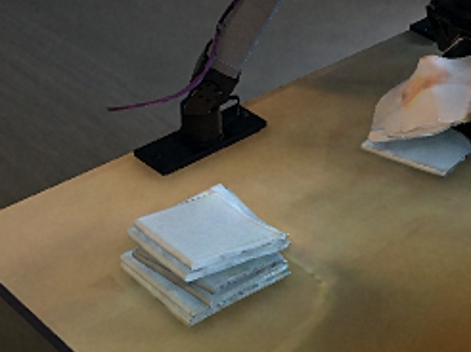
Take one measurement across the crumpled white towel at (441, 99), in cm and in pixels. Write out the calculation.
True size ~ 11.4 cm
Edge pixels: (434, 55), (447, 128)
Size in pixels = sqrt((447 - 434)**2 + (128 - 55)**2) = 74 px
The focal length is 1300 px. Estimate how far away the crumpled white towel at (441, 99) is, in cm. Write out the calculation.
Depth = focal length * true size / size in pixels = 1300 * 11.4 / 74 = 200.3 cm
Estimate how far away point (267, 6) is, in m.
1.875
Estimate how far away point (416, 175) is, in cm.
196.3
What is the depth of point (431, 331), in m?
1.657
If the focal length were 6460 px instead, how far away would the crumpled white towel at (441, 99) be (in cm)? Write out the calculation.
Depth = focal length * true size / size in pixels = 6460 * 11.4 / 74 = 995.2 cm
